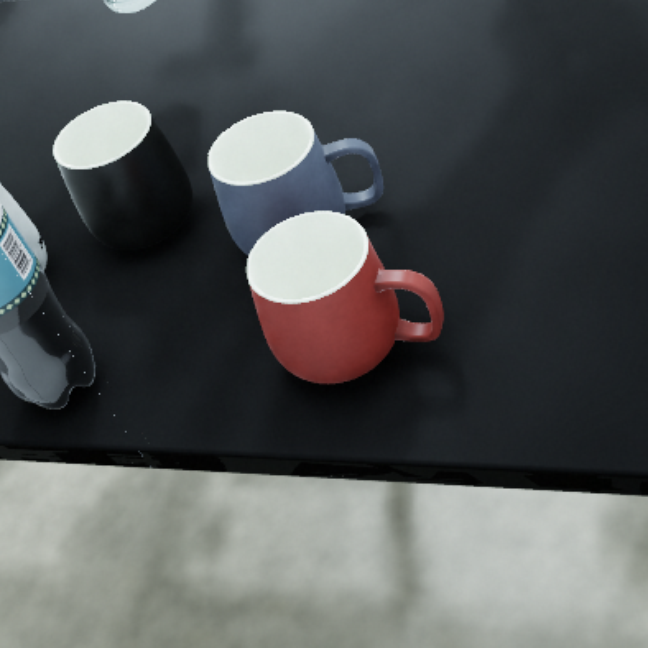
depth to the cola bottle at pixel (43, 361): 72 centimeters.
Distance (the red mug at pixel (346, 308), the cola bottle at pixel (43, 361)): 22 centimeters.
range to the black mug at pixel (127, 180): 80 centimeters.
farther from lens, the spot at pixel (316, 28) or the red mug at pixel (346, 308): The spot at pixel (316, 28).
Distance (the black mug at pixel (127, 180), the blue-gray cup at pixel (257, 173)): 10 centimeters.
